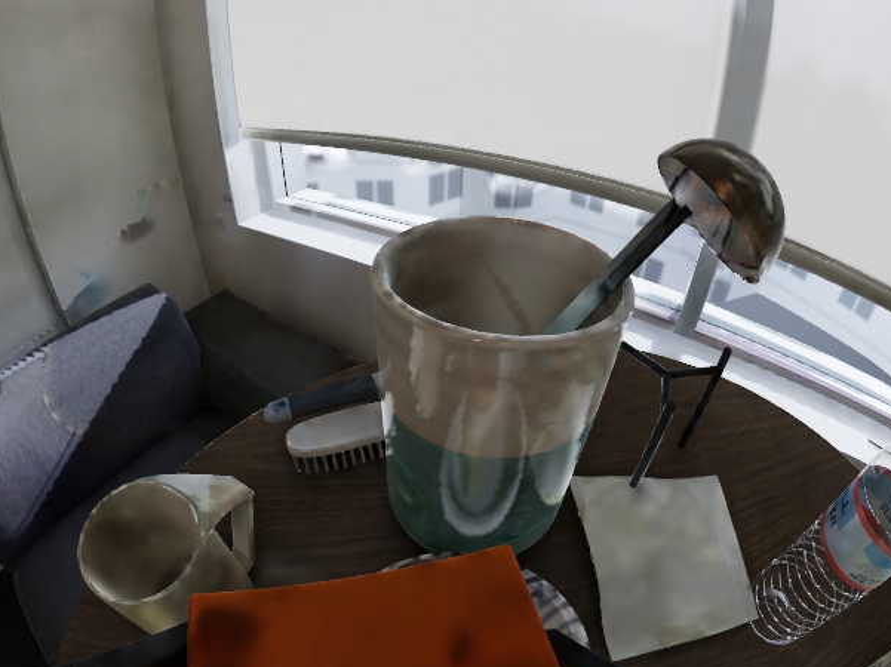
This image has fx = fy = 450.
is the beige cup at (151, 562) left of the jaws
yes
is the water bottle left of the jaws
no
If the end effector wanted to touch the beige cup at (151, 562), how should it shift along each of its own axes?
0.170 m left; 0.081 m down; 0.166 m forward
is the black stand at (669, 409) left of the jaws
no
